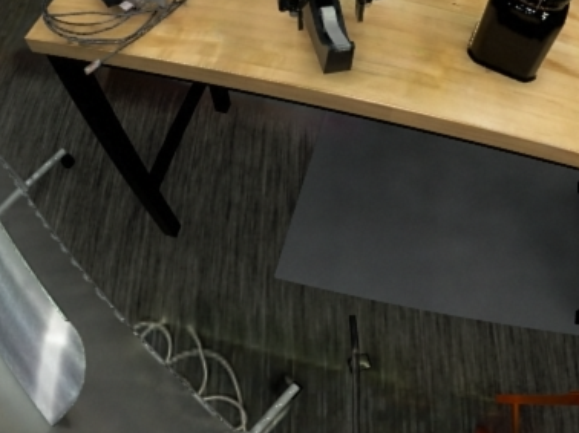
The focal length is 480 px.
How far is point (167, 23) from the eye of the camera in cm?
73.6

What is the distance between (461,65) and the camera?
67.6 cm

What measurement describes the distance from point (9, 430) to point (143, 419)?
0.330 metres

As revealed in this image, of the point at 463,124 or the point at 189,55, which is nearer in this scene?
the point at 463,124

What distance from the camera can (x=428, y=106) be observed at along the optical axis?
25.45 inches

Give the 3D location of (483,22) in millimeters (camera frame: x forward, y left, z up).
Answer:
(613, -272, 280)

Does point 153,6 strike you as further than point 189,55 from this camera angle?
Yes

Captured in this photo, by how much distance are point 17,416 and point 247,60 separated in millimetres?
565

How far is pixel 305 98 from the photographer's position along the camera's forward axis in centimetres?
69.1

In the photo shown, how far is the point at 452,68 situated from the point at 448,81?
3.1 centimetres

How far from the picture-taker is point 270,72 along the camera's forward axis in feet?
2.237

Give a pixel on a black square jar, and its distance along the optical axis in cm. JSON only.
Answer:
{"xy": [518, 51], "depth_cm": 61.1}

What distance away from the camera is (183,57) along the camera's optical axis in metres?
0.703

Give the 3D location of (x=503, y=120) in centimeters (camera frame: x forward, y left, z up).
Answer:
(63.2, -30.4, 13.7)

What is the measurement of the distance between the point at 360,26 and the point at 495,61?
219 mm

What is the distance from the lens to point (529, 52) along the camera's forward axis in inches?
23.74

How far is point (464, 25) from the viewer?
0.712 m

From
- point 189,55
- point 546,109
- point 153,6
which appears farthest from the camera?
point 153,6
